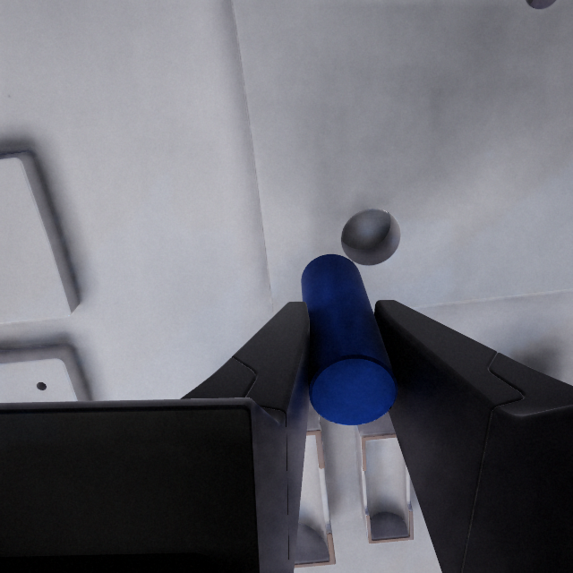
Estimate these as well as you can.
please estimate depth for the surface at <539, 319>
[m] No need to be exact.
0.17 m
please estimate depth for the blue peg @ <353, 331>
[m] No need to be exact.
0.09 m
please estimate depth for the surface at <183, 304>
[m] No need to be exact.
0.17 m
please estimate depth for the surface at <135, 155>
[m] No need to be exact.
0.15 m
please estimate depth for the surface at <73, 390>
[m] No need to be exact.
0.17 m
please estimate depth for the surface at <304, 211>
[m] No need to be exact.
0.14 m
